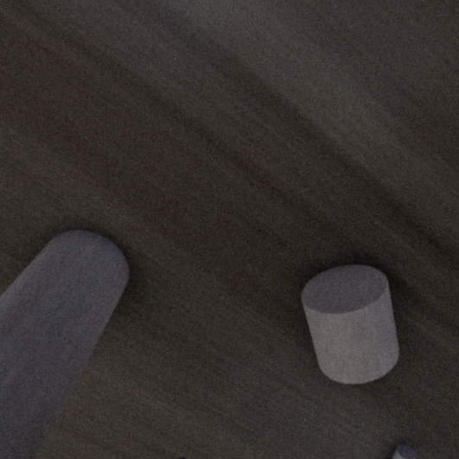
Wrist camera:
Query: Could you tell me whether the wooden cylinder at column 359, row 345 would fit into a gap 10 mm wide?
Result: no
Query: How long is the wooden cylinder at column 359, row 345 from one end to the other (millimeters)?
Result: around 41 mm
